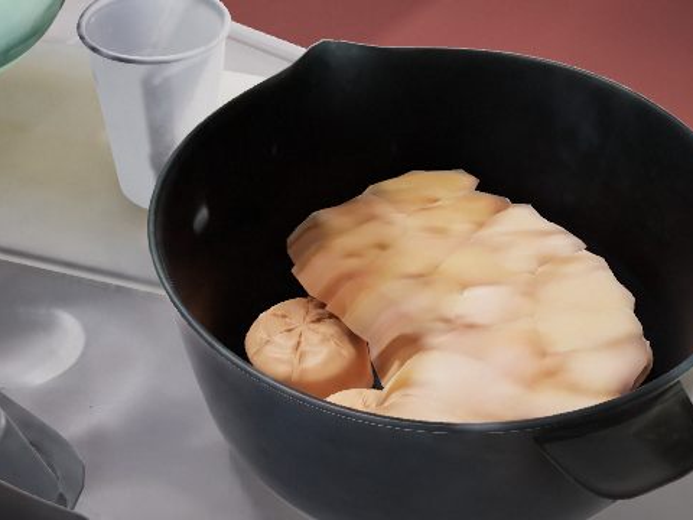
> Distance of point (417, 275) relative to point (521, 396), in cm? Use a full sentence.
Taking depth into account, point (521, 396) and point (417, 275) are 7.5 cm apart.
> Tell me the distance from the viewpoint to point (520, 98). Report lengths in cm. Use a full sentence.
The distance between the lens and point (520, 98) is 45.6 cm.
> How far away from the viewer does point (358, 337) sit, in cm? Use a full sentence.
The depth of point (358, 337) is 42.2 cm.
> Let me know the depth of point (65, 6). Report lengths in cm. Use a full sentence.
In this image, the depth of point (65, 6) is roughly 70.9 cm.
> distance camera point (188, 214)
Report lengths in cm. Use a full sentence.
Point (188, 214) lies at roughly 40.6 cm from the camera.
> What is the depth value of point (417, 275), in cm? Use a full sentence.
Measured from the camera, point (417, 275) is 41.8 cm away.
